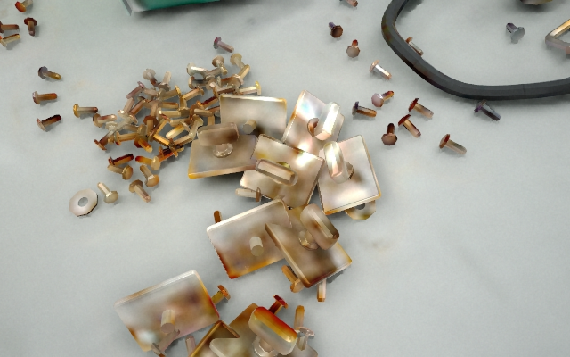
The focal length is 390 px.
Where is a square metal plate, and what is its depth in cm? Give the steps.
Location: (168, 311)
Opposite edges: (127, 327), (208, 294)
Apparent size = √((208 - 127)² + (327 - 294)²) = 87 px
Real size ≈ 2.5 cm
Distance from the camera = focal length · real size / apparent size = 390 · 2.5 / 87 = 11.2 cm
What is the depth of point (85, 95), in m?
0.17
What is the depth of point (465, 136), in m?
0.14
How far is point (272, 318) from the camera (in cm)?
10.5
